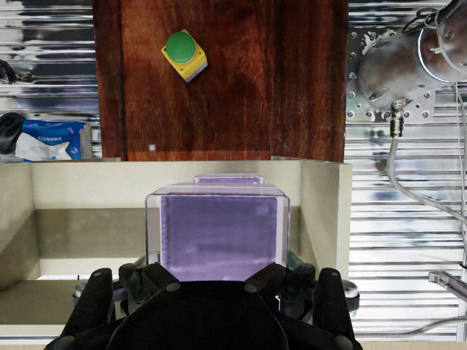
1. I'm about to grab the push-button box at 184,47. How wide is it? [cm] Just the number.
7.1
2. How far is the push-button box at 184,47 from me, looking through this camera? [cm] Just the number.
47.7
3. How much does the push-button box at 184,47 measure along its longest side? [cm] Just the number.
10.1
